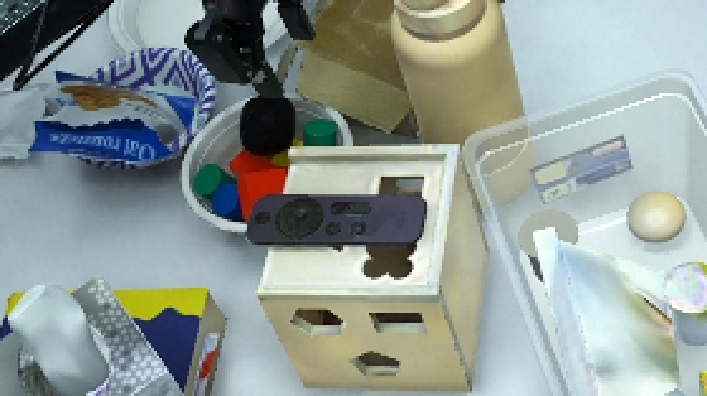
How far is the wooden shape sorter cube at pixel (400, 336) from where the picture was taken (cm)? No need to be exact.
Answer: 107 cm
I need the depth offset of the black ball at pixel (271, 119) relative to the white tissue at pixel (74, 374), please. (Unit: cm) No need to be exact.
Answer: 26 cm
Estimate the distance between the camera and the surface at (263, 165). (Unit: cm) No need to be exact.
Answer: 127 cm
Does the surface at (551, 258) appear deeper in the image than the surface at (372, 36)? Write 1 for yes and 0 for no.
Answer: 0
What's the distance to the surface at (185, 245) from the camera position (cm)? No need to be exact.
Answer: 128 cm
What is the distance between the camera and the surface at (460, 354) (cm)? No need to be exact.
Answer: 109 cm
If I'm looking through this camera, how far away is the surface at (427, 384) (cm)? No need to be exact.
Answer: 112 cm
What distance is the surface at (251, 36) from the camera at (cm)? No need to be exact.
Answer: 105 cm
